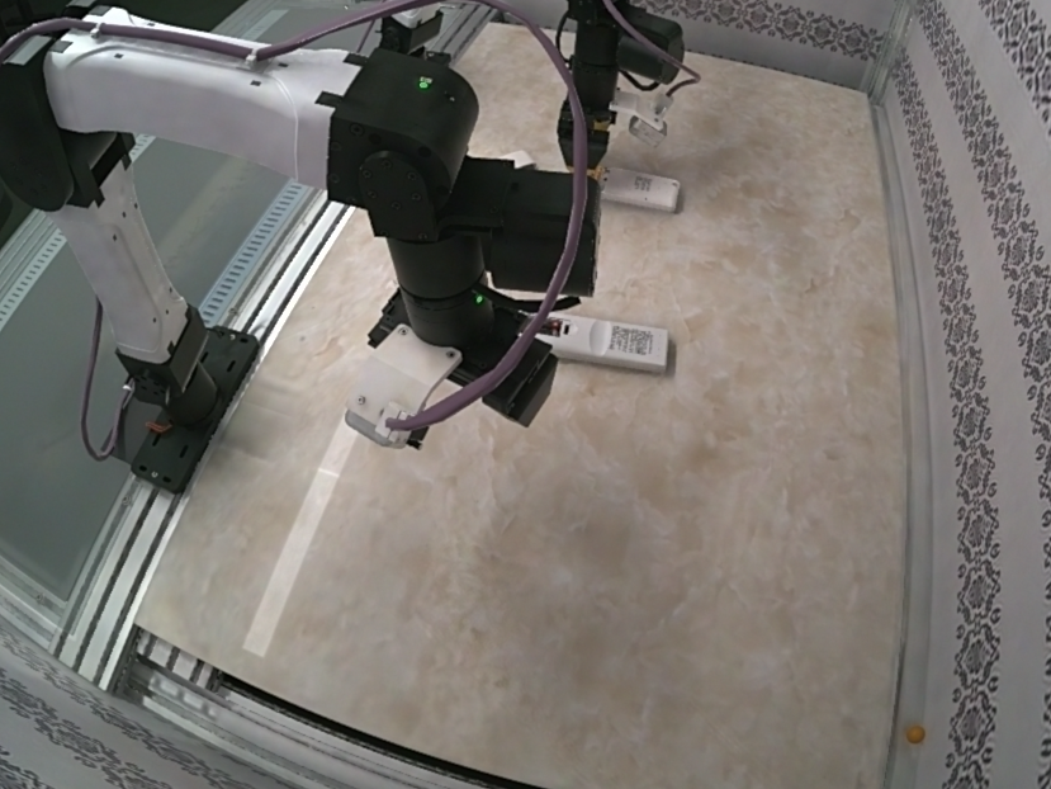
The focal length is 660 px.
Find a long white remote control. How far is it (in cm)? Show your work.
Location: (631, 354)
Endpoints: (556, 334), (666, 351)
Span in the image = sqrt((666 - 556)**2 + (351 - 334)**2) = 111 px
Physical span ~ 11.7 cm
Depth = focal length * physical span / span in the image = 660 * 11.7 / 111 = 69.6 cm
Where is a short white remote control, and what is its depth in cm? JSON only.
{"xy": [653, 192], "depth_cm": 82.9}
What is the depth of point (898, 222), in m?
0.876
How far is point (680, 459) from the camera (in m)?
0.630
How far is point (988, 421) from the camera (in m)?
0.542
